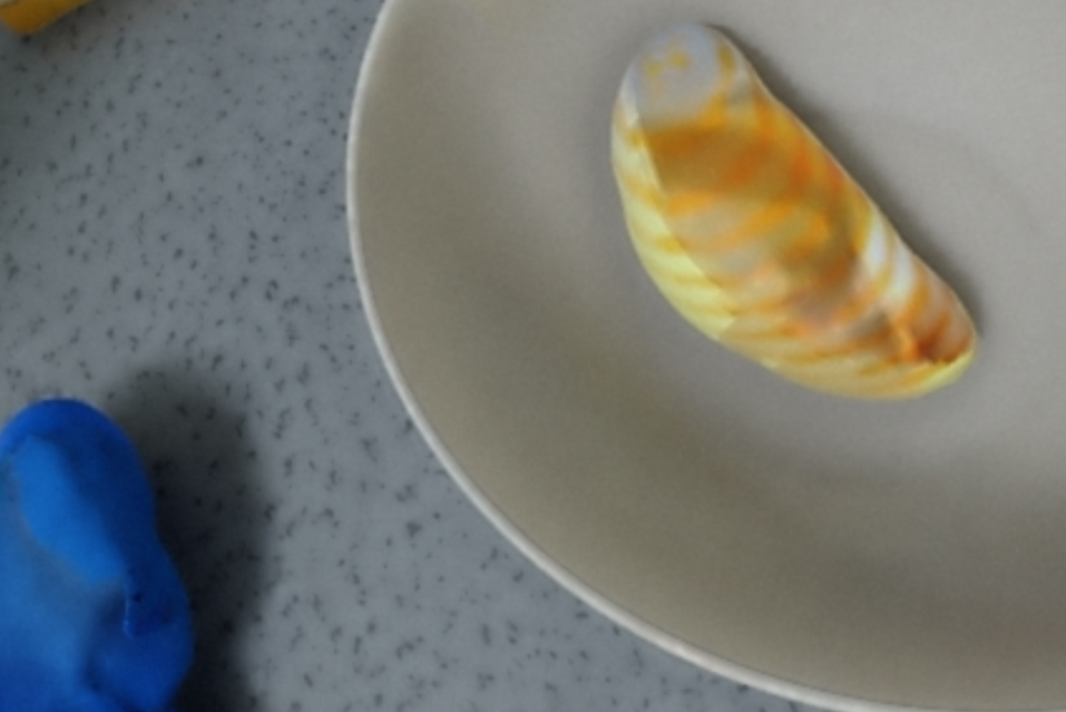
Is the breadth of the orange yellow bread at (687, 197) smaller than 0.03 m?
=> nope
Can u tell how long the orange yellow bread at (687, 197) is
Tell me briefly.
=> It's 0.092 m long.
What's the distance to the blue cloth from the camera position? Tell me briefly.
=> Maybe 0.254 m.
